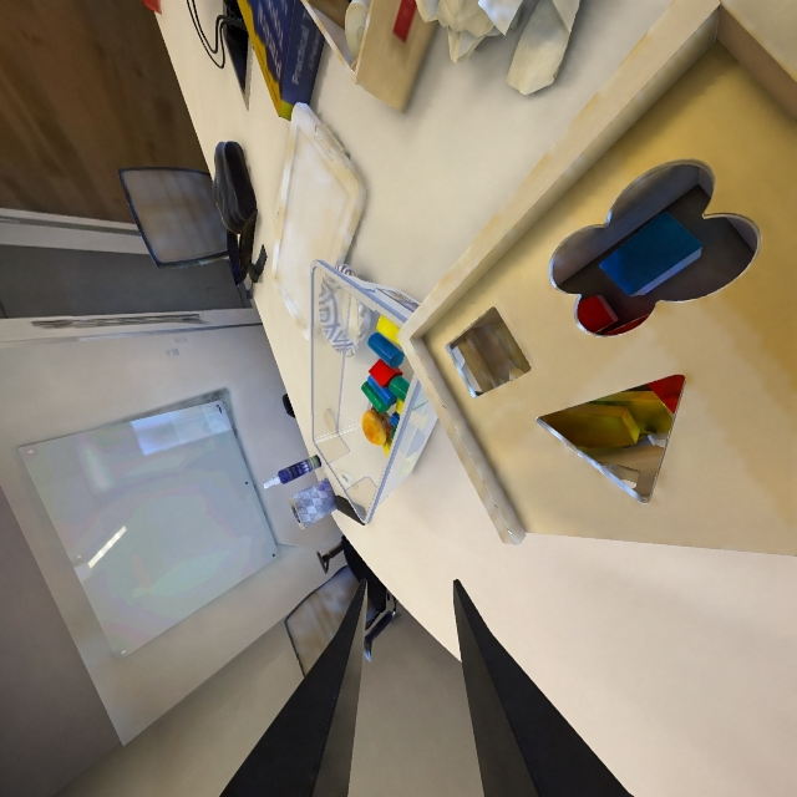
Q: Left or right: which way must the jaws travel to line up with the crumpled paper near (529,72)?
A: right
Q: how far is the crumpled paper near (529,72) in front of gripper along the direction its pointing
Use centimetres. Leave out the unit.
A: 3.8
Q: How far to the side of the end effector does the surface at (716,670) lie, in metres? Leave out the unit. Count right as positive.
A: +0.250
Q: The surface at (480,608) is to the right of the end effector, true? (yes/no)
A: Yes.
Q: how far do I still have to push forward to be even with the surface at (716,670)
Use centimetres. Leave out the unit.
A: 8.2
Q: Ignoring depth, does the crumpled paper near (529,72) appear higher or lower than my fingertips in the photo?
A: Higher.
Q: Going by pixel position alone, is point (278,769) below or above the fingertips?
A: Below.
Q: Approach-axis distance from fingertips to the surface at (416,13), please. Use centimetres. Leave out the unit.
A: 6.1
